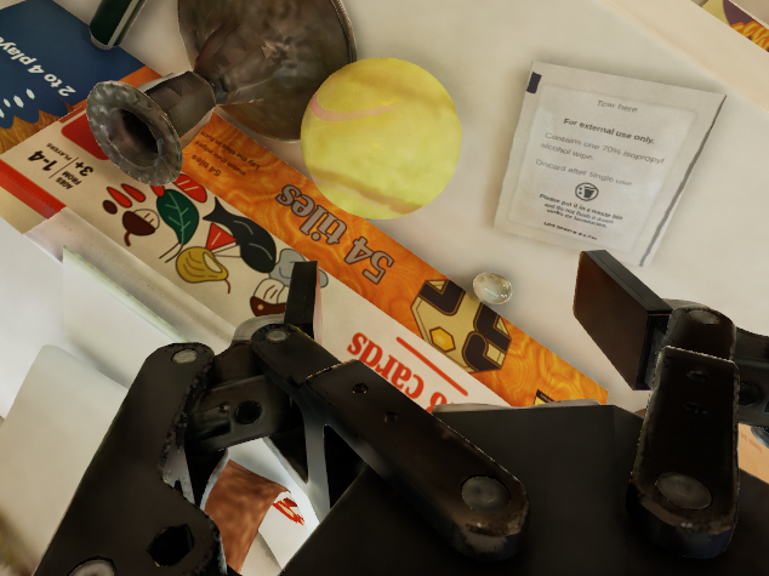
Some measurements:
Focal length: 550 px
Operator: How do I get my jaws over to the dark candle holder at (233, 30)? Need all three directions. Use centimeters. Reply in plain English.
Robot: It's 7.6 centimetres left, 7.0 centimetres up and 8.9 centimetres forward.
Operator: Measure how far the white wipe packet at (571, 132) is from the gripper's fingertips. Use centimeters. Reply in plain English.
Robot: Something like 8.8 centimetres.
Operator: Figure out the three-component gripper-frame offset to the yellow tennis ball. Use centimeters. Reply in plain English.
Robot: 1.6 centimetres left, 2.9 centimetres up and 3.3 centimetres forward in the gripper frame.
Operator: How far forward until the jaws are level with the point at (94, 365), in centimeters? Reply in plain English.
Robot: About 7.1 centimetres, forward only.
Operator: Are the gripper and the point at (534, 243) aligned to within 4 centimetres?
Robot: No.
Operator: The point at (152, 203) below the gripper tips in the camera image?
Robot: No.
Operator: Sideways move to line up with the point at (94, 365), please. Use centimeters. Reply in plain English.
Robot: Looks like 15.2 centimetres left.
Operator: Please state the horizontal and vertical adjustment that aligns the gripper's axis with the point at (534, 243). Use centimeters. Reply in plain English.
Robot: Aligning the claw with the point at (534, 243) in the gripper's frame takes 6.0 centimetres right and 2.3 centimetres down.
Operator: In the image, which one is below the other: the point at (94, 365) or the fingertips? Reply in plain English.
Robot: In the image, the point at (94, 365) is below the fingertips.
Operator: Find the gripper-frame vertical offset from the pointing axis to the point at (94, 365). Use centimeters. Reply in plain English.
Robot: Nudge it 8.3 centimetres down.
